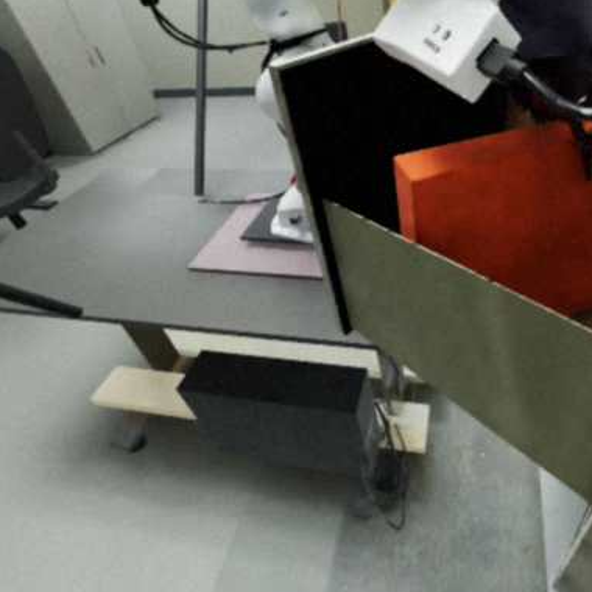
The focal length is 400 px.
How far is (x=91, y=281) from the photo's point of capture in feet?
3.49

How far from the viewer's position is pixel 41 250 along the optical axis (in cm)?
121.3

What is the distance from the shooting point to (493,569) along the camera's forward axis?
1.11m

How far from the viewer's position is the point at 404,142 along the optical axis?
367 mm

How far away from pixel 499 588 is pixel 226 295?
1021mm

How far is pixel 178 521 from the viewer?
1490mm

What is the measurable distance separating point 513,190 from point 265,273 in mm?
675

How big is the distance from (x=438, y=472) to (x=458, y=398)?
1.09 meters

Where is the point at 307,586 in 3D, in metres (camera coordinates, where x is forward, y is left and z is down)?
(1.253, -0.084, 0.731)

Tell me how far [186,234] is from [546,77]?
98.7cm

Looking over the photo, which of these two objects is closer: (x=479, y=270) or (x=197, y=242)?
(x=479, y=270)

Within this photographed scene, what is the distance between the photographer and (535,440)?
0.977ft

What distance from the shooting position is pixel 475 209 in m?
0.28

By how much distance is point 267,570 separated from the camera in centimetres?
131.3

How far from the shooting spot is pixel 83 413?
1.89 m

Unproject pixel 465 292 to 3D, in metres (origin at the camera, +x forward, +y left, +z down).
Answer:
(0.258, -0.122, -0.005)

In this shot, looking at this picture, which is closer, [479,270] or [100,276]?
[479,270]

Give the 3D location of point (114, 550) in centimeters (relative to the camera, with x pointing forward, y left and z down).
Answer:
(149.8, 44.9, 68.1)

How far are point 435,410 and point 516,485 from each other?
1.084 feet

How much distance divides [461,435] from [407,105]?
50.26 inches
